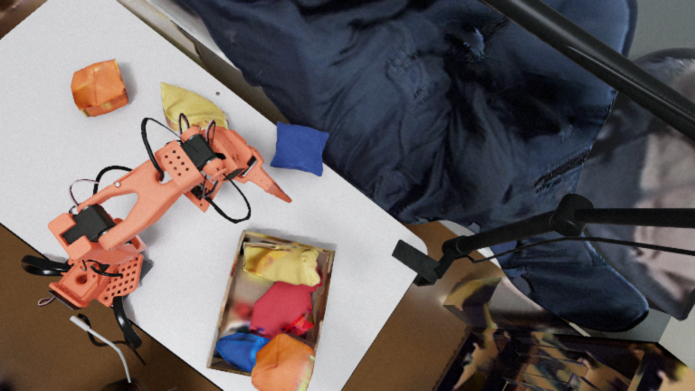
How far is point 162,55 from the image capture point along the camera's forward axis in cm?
84.9

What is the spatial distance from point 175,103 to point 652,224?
0.666 metres

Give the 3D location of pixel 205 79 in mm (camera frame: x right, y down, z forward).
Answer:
(-251, -206, 857)

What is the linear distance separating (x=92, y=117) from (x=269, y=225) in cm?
34.1

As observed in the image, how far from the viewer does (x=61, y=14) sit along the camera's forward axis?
826mm

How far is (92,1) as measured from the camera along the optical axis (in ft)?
2.766

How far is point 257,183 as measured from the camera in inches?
25.24

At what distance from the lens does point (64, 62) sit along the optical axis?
81.0 centimetres

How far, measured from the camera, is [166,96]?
77.1cm

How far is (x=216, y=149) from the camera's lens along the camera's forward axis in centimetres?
58.1

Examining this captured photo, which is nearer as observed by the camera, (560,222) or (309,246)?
(560,222)

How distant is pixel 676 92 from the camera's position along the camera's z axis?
0.292 m

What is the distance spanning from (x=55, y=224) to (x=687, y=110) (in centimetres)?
56.5

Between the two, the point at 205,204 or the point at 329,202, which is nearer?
the point at 205,204

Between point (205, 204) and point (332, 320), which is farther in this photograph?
point (332, 320)

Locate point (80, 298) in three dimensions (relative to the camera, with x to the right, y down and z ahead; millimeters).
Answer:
(-364, 140, 662)

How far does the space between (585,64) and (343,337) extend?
2.053ft
